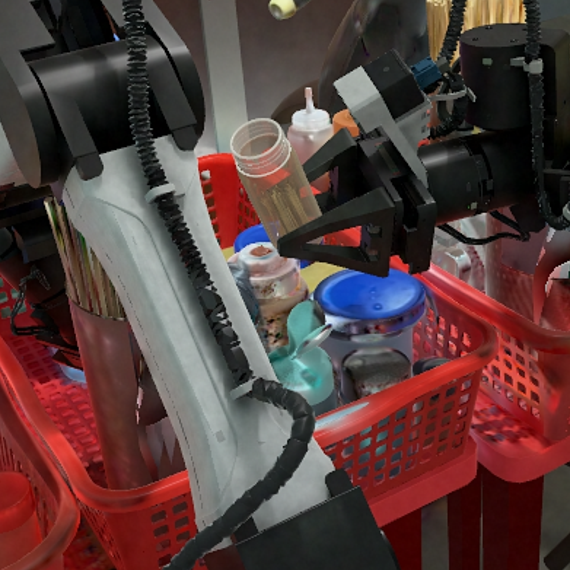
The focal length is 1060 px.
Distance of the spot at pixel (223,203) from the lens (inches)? The image puts the spot at pixel (223,203) at a depth of 45.0 inches.
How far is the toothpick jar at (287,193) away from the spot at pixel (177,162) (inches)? The toothpick jar at (287,193) and the spot at pixel (177,162) sit about 6.4 inches from each other.
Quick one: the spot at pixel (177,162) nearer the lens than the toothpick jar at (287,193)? yes
